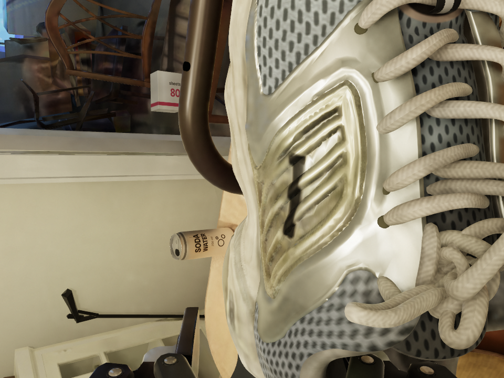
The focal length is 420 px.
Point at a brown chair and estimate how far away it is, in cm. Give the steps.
Location: (53, 9)
Opposite edges: (46, 30), (153, 43)
Size in the image = √((153 − 46)² + (43 − 30)²) = 108 px
Physical size ≈ 44.7 cm
Distance from the camera = focal length × physical size ÷ size in the image = 420 × 44.7 ÷ 108 = 173.8 cm
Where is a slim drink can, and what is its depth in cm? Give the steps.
Location: (192, 247)
Opposite edges: (200, 230), (203, 257)
Size in the image = √((203 − 200)² + (257 − 230)²) = 27 px
Physical size ≈ 5.7 cm
Distance from the camera = focal length × physical size ÷ size in the image = 420 × 5.7 ÷ 27 = 88.7 cm
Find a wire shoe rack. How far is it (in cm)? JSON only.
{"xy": [208, 42], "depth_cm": 20.2}
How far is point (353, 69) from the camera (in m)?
0.134
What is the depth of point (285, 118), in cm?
14.8
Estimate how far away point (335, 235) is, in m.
0.141
